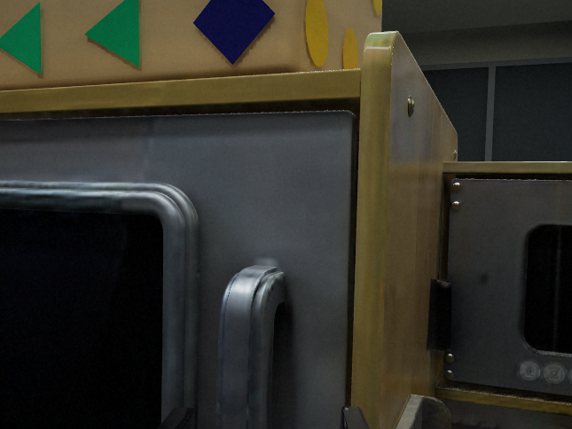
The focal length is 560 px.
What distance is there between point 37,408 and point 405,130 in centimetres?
22.8

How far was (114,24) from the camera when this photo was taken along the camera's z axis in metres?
0.275

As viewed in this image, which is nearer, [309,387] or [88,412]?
[309,387]

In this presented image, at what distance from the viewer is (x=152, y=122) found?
0.843ft

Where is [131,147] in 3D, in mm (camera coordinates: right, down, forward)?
(-71, -31, 261)

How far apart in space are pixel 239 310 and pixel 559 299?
0.981ft

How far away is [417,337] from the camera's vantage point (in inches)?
12.70

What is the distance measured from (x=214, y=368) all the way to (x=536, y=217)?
0.277 m

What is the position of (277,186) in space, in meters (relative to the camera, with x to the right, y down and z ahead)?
(-0.004, -0.012, 0.235)

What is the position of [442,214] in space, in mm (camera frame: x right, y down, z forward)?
(123, 0, 439)

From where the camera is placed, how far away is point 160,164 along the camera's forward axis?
256 mm

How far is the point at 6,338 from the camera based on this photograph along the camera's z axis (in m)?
0.290

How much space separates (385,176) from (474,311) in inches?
9.81

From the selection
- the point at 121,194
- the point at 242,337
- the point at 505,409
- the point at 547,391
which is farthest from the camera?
the point at 505,409

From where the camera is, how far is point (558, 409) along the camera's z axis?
40.3cm

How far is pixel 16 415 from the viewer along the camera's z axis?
28.9 cm

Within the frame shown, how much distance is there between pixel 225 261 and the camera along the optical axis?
0.803ft

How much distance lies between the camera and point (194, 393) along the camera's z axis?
0.818ft

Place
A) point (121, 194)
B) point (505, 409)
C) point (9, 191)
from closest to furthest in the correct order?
point (121, 194) < point (9, 191) < point (505, 409)

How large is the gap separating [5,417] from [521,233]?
0.355 m

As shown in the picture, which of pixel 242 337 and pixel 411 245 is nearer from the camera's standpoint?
pixel 242 337

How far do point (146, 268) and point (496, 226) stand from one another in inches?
10.82

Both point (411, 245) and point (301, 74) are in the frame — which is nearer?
point (301, 74)
